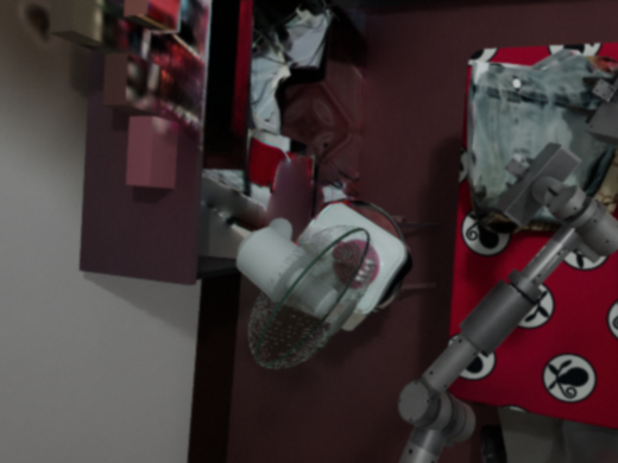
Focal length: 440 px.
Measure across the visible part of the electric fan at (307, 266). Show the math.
Physical size ≈ 37.9 cm
Edge pixels: (276, 218), (350, 331)
Apparent size = √((350 - 276)² + (331 - 218)²) = 135 px
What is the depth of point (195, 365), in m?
1.698
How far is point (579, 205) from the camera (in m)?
0.600
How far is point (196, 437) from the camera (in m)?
1.732
